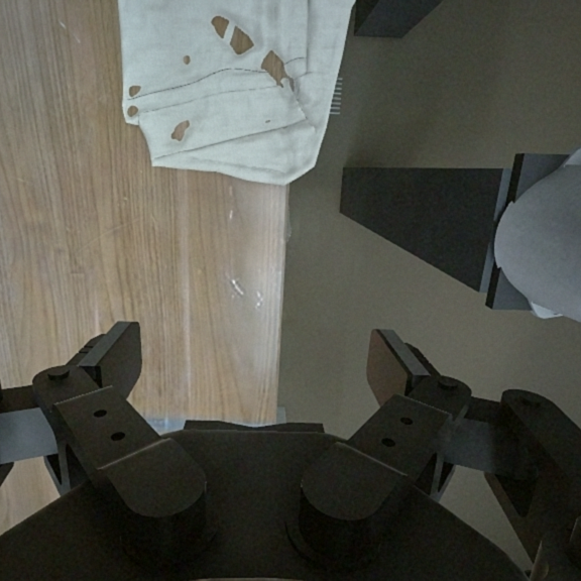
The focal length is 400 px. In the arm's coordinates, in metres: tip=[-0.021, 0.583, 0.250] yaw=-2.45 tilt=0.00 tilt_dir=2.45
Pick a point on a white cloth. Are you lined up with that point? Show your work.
White cloth: at (304, 33)
Going straight down, the gripper lands at: (258, 228)
Offset right in the picture ≈ 0.037 m
Offset up in the picture ≈ 0.187 m
Picture right, in the arm's axes = (cos(yaw), sin(yaw)) = (cos(-2.45), sin(-2.45)) = (-0.770, -0.638)
Picture up, in the arm's axes = (-sin(yaw), cos(yaw)) = (0.638, -0.770)
Move = offset right · picture right + offset up · picture up = 0.037 · (-0.770, -0.638) + 0.187 · (0.638, -0.770) = (0.091, -0.168) m
New position = tip + move = (-0.021, 0.583) + (0.091, -0.168) = (0.070, 0.415) m
Distance to move = √(0.091² + (-0.168)²) = 0.191 m
Lined up (within 0.02 m)? 0.191 ≥ 0.02, so no
